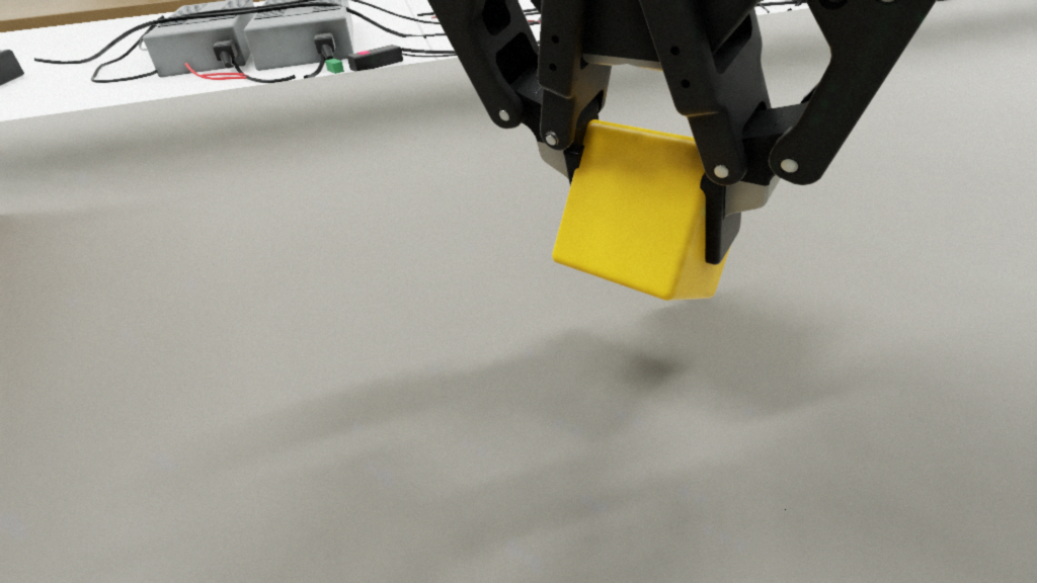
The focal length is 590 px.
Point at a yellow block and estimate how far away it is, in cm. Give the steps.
Position in the image: (621, 238)
Endpoints: (630, 288), (673, 133)
Span in the image = √((673 - 630)² + (288 - 133)²) = 161 px
Actual span ≈ 5.1 cm
Depth = focal length × actual span / span in the image = 590 × 5.1 / 161 = 18.7 cm
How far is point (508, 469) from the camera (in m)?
0.200
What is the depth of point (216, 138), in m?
0.506
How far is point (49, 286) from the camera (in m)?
0.323
